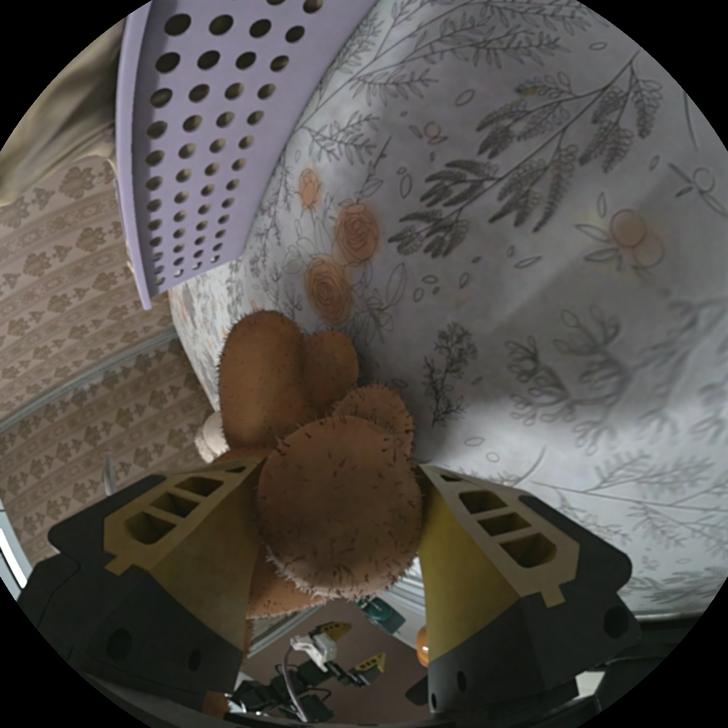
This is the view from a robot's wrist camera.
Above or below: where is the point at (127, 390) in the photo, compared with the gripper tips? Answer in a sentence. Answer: The point at (127, 390) appears above the gripper tips in the photo.
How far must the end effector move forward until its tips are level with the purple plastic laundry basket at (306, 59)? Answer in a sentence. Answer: The forward offset of the purple plastic laundry basket at (306, 59) from the gripper's fingertips along the gripper's axis is 43 millimetres.
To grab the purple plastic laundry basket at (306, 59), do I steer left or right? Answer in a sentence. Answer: Relative to the gripper, the purple plastic laundry basket at (306, 59) is on the left.
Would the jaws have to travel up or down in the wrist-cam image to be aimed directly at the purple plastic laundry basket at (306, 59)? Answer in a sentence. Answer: In the camera picture, the vertical way to aim at the purple plastic laundry basket at (306, 59) is up.
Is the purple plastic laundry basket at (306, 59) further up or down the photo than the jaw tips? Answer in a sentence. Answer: The purple plastic laundry basket at (306, 59) is further up in the photo.
